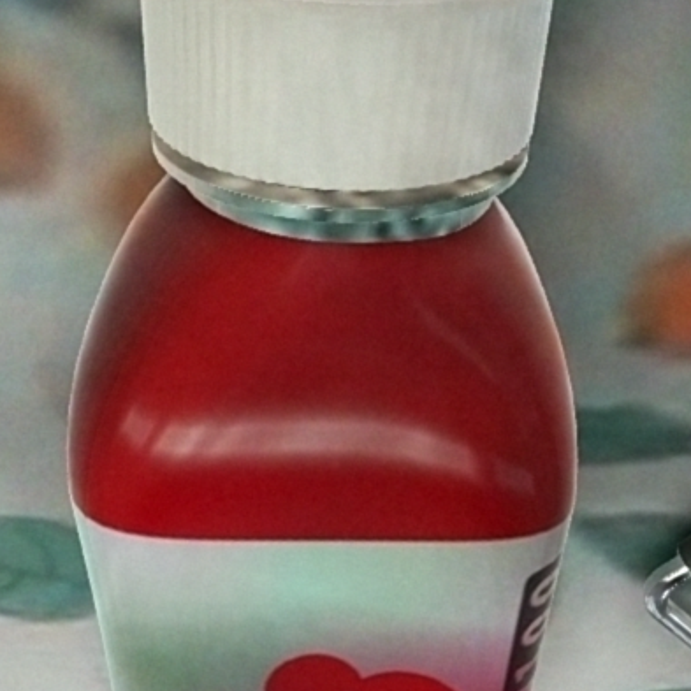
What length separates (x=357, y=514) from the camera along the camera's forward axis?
0.100 meters

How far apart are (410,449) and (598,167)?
0.065 m

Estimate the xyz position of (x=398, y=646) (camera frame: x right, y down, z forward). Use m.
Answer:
(0.006, 0.035, 0.111)

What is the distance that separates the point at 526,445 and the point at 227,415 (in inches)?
1.21

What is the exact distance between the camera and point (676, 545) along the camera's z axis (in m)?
0.186

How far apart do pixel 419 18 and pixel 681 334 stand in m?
0.094

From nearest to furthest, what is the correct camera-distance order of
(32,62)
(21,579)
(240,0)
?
1. (240,0)
2. (32,62)
3. (21,579)

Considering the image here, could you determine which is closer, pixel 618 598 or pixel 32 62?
pixel 32 62

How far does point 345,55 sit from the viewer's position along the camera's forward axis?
0.083 meters

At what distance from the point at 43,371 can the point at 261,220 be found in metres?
0.079

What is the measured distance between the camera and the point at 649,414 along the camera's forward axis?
168 mm

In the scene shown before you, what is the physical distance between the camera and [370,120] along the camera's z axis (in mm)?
86

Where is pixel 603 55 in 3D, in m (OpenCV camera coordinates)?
(0.034, -0.038, 0.133)

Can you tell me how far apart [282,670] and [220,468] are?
3.1 centimetres

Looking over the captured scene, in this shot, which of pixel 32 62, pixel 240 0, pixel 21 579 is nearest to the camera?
pixel 240 0

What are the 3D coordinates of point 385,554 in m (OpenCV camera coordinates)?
(0.004, 0.022, 0.103)

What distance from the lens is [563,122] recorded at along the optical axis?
13.9 cm

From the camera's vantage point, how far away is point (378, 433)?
0.096m

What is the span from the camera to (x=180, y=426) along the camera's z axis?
96mm

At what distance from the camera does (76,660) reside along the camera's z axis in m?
0.201

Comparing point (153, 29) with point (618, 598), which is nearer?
point (153, 29)

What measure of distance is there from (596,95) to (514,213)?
0.020 metres

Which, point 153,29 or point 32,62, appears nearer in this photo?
point 153,29
